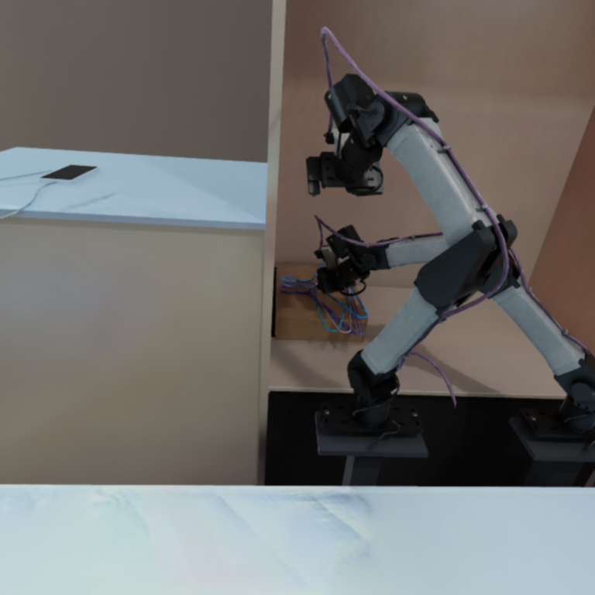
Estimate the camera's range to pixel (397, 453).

786 millimeters.

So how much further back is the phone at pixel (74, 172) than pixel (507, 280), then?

202 millimeters.

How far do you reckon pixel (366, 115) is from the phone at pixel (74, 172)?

745 millimeters.

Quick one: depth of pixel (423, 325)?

633 millimeters.

